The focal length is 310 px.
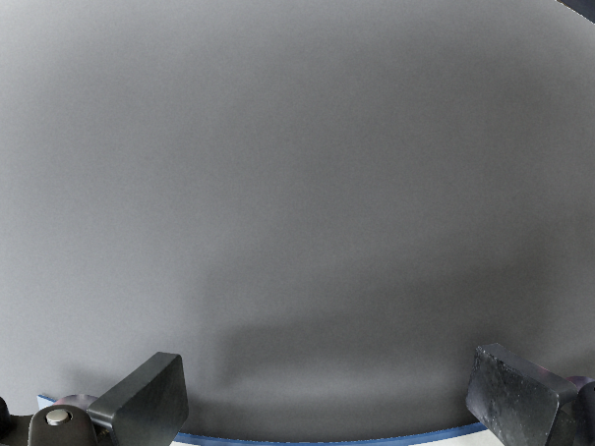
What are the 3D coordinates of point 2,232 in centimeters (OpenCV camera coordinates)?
(-13.2, 0.3, 9.7)

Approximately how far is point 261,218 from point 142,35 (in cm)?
9.8

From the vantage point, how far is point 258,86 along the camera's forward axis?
0.103 m

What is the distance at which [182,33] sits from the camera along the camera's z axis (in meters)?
0.107

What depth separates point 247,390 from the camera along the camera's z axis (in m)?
0.089

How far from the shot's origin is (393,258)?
94 mm

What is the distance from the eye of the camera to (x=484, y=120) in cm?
10.1

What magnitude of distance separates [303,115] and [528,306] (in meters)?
0.107

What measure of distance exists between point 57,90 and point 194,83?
72 mm

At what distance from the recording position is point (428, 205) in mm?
97

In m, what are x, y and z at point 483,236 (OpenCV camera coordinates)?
(0.064, 0.004, 0.095)

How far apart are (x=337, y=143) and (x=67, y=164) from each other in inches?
4.10

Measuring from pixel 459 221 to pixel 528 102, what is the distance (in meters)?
0.068

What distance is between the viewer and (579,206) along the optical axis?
0.315 feet

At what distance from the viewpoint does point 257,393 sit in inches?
3.50

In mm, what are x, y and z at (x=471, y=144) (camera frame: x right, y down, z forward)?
(63, -29, 99)

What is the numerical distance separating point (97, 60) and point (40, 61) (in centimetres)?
4.6

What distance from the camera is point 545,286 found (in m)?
0.092
